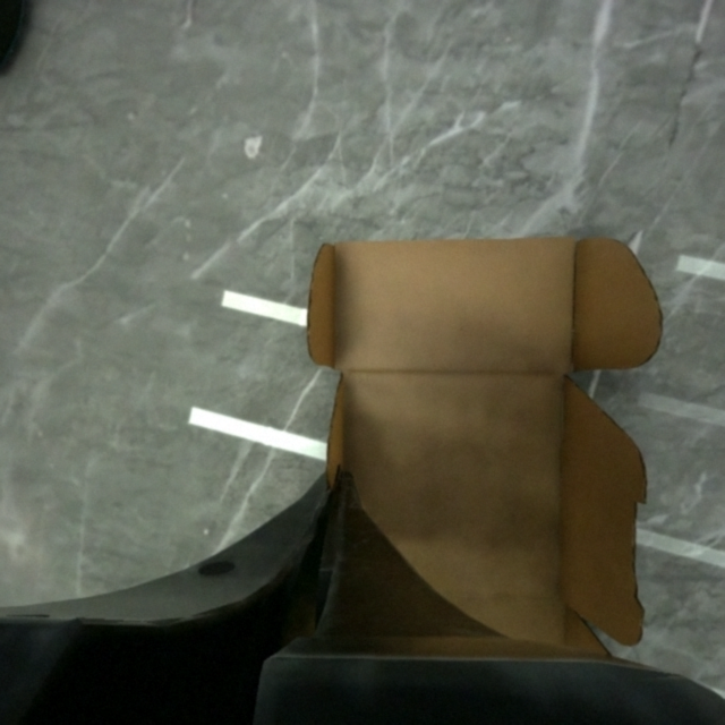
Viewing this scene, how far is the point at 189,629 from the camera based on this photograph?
2.4 centimetres

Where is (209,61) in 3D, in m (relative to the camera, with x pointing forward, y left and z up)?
(0.145, 0.073, 0.144)

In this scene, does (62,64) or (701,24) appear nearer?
(701,24)

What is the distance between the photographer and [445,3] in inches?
5.31

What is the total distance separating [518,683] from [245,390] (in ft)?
0.49

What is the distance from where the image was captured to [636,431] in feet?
0.44

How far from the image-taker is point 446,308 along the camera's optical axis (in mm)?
137

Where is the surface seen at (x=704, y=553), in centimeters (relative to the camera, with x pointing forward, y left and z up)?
(13.2, -14.9, -8.3)

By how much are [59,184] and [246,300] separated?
0.375 ft

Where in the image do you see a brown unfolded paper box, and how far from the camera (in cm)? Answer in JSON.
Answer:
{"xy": [462, 370], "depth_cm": 13.7}

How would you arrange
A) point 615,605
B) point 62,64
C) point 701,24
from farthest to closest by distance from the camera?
point 62,64
point 701,24
point 615,605

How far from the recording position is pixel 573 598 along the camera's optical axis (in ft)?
0.40

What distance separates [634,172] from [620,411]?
4.08 inches

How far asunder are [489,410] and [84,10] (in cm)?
27.6

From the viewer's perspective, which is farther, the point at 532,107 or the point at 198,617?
the point at 532,107

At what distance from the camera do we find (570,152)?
132 mm

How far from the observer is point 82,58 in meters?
0.15

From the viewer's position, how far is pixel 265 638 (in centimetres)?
4.1
